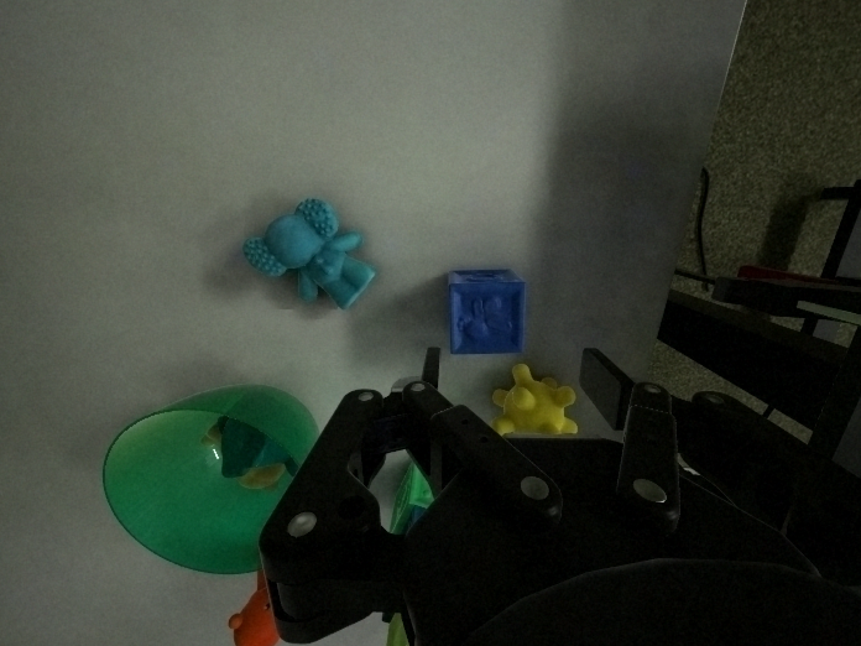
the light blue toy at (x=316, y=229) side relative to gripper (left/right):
Left
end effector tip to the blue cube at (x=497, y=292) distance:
62 mm
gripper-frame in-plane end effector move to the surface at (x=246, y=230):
Left by 199 mm, then up by 60 mm
